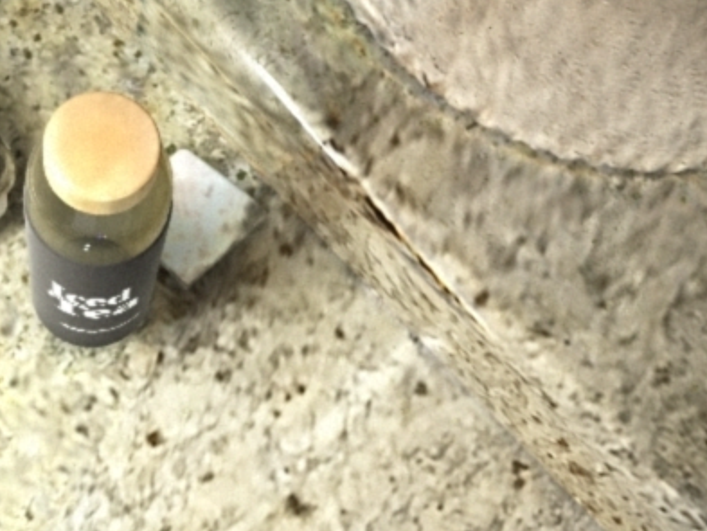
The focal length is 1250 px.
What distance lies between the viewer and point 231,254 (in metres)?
0.763

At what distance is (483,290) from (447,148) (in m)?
0.080

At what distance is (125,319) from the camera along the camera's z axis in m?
0.685

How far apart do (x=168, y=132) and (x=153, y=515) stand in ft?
0.778

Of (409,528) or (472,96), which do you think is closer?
(472,96)

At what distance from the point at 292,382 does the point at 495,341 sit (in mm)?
139

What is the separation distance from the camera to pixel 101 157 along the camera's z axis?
523 millimetres

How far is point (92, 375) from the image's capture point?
722 millimetres

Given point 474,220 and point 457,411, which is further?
point 457,411

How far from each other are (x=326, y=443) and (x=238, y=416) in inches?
2.16

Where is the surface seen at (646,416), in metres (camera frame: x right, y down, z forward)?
(0.152, 0.079, 0.664)

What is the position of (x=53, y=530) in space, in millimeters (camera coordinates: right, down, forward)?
(-169, 149, 691)

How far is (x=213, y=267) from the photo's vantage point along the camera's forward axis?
2.487ft

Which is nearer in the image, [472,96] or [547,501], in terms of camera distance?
[472,96]

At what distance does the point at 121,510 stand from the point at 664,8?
16.58 inches

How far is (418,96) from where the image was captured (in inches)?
27.18

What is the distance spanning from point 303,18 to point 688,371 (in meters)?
0.279

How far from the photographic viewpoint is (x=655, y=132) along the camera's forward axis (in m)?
0.711

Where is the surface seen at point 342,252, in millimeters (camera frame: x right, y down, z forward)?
(-7, -8, 770)

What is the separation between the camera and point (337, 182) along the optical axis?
0.679 meters

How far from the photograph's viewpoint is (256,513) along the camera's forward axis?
72.0 cm
